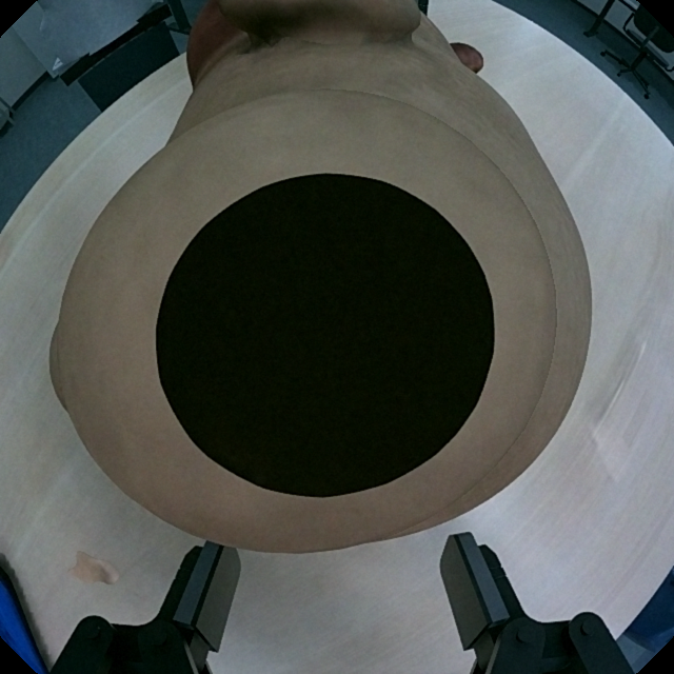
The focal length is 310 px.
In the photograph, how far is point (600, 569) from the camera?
116 mm

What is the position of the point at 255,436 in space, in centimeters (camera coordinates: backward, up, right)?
(-11.5, -3.9, -3.2)

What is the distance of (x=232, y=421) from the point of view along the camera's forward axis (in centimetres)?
11.6

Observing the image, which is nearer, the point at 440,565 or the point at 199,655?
the point at 199,655

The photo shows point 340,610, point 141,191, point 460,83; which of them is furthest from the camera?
point 340,610

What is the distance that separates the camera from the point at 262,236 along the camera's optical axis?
0.142m

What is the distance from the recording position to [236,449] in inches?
4.18

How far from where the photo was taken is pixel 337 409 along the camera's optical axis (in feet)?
0.430

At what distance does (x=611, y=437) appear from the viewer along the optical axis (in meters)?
0.132

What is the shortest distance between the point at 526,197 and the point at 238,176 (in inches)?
1.47

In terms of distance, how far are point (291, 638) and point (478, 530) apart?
4.88 inches

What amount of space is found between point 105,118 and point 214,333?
0.831 feet

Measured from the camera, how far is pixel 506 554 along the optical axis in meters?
0.124

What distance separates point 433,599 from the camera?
121mm

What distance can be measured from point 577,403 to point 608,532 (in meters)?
0.105

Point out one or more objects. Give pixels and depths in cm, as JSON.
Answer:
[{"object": "brown capybara", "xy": [283, 348], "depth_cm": 14.0}]

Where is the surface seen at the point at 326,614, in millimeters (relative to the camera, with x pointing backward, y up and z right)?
(-120, -150, -5)

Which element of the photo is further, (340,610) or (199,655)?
(340,610)
